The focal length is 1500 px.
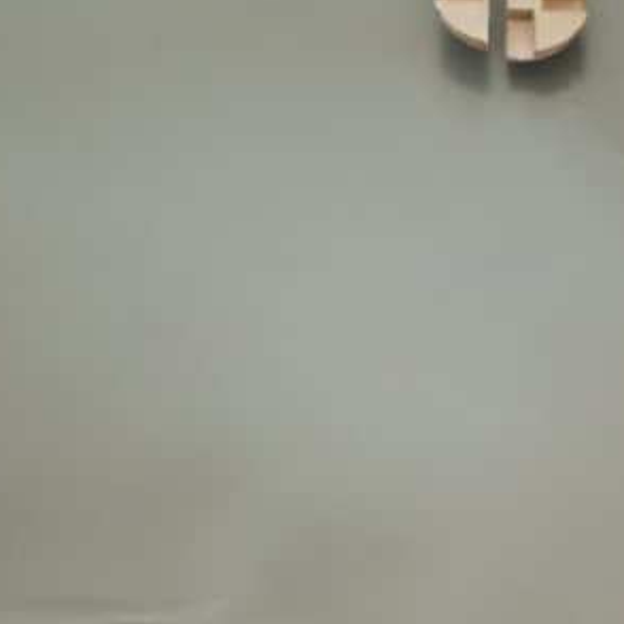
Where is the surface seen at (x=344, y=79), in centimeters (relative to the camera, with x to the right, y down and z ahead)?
(1.4, -10.0, 64.2)

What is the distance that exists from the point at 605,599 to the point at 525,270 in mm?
135

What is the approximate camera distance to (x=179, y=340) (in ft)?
1.898

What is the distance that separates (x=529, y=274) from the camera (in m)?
0.586

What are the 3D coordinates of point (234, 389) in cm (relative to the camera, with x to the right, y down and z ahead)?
(-2.8, 2.8, 56.6)

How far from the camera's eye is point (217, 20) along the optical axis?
662mm

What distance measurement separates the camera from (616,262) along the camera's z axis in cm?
58.7

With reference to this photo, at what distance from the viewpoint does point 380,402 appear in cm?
56.1

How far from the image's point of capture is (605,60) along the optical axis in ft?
2.104

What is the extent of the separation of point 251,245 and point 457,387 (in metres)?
0.102

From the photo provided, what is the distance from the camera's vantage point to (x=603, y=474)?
541 millimetres

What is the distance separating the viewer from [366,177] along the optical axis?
614 millimetres

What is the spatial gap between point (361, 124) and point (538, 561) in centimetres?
20.3

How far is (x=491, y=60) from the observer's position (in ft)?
2.112

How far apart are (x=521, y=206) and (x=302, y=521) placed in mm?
159

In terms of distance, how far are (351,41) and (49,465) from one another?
0.745 ft

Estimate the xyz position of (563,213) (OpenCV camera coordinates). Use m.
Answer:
(0.101, -0.040, 0.601)
